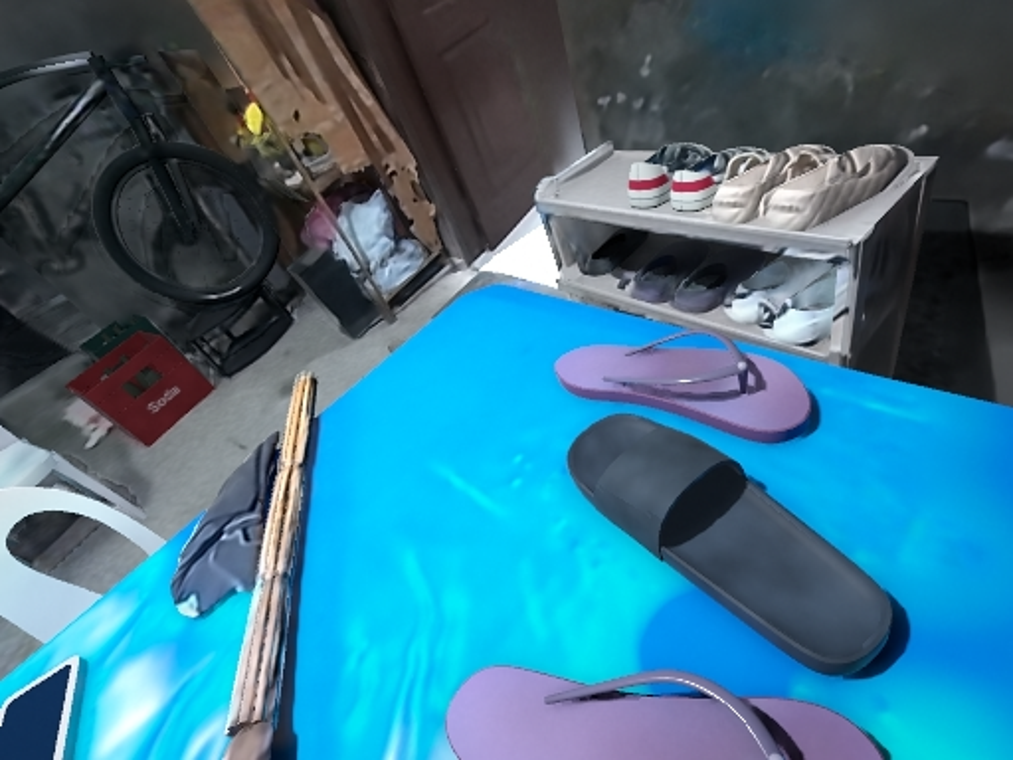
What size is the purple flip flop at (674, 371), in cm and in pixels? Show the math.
Physical size ≈ 23.6 cm
Edge pixels: (581, 347), (811, 406)
Size in pixels = √((811 − 581)² + (406 − 347)²) = 237 px
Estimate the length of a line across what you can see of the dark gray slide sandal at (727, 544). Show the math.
Physical size ≈ 8.9 cm
Edge pixels: (696, 586), (766, 493)
Size in pixels = √((766 − 696)² + (586 − 493)²) = 116 px
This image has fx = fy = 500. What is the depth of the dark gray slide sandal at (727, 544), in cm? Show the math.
Distance from the camera = focal length × physical size ÷ size in pixels = 500 × 8.9 ÷ 116 = 38.4 cm
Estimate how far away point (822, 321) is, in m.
0.794
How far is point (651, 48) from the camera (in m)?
1.096
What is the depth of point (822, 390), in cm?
45.5
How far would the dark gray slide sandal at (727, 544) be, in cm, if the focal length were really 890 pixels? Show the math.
Distance from the camera = focal length × physical size ÷ size in pixels = 890 × 8.9 ÷ 116 = 68.3 cm
